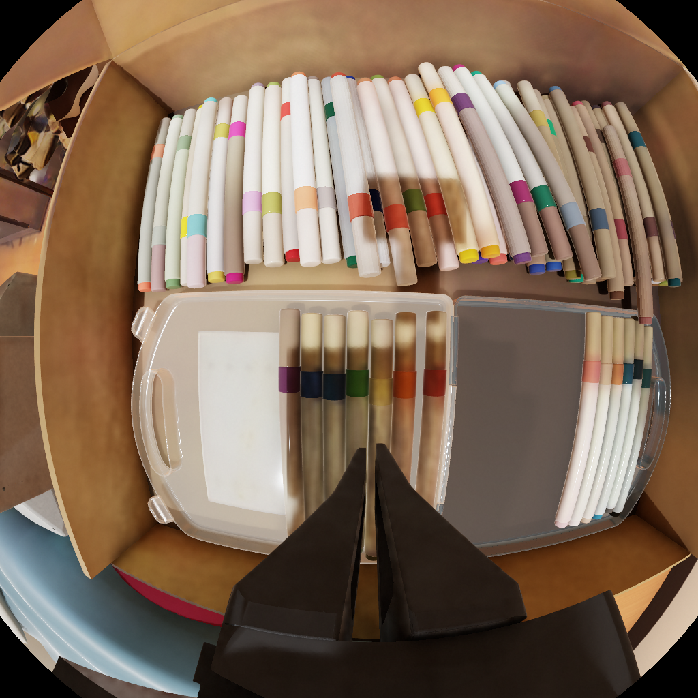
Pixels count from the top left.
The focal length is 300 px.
> Find the distance between the white marker near (x=302, y=134) and the camera.
Approximately 12.5 cm
> Find the distance between the spot at pixel (x=474, y=600) and the camera.
Approximately 3.2 cm
> Find the distance between the spot at pixel (x=345, y=657) and the camera.
Approximately 2.7 cm
> Find the distance between the spot at pixel (x=313, y=392) and the camera.
Approximately 13.3 cm
> Find the distance between the spot at pixel (x=164, y=67) and the camera.
Approximately 10.1 cm
